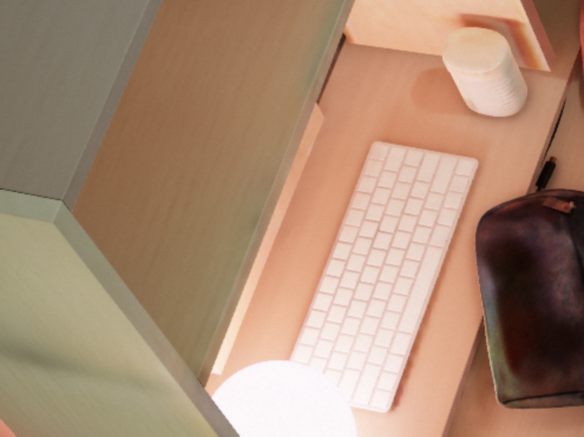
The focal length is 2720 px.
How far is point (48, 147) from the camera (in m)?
1.89
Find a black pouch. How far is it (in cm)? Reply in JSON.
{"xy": [549, 332], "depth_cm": 252.5}
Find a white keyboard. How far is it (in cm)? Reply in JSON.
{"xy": [402, 212], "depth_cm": 267.1}
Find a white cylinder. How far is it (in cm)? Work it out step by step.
Position in the image: (486, 101)
Endpoints: (463, 99), (524, 81)
Span in pixels = √((524 - 463)² + (99 - 81)²) = 64 px
Actual span ≈ 6.3 cm
Depth = focal length × actual span / span in pixels = 2720 × 6.3 / 64 = 267.8 cm
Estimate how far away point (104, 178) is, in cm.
221.9
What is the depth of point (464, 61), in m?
2.64
